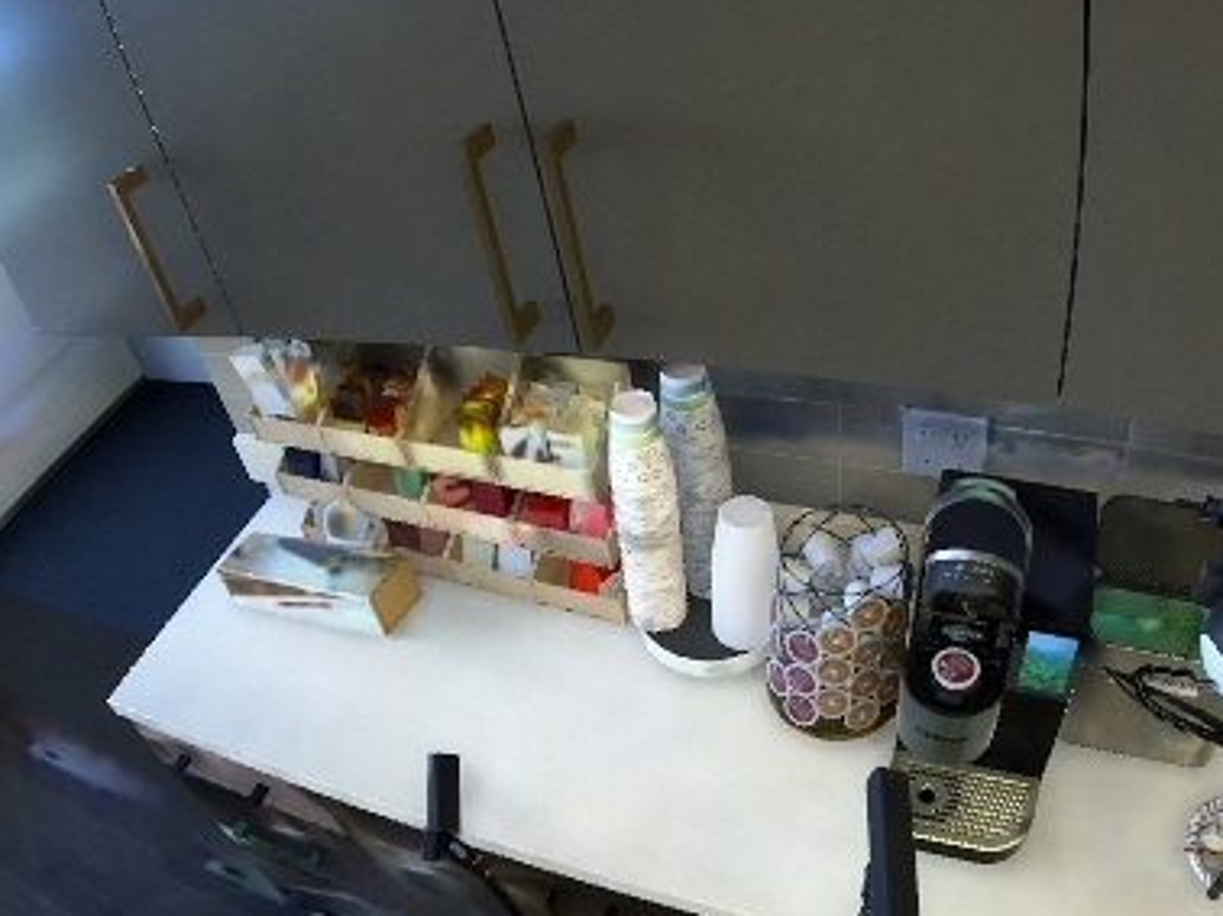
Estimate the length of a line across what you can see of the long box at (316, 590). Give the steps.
True size ≈ 14.2 cm
Endpoints: (310, 621), (326, 541)
Apparent size = sqrt((326 - 310)^2 + (621 - 541)^2) = 82 px
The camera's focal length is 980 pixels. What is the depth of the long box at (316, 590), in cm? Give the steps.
Depth = focal length * true size / apparent size = 980 * 14.2 / 82 = 169.7 cm
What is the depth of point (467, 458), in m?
1.399
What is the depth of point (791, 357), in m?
0.860
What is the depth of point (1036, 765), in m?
1.079
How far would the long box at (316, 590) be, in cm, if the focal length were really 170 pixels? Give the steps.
Depth = focal length * true size / apparent size = 170 * 14.2 / 82 = 29.4 cm
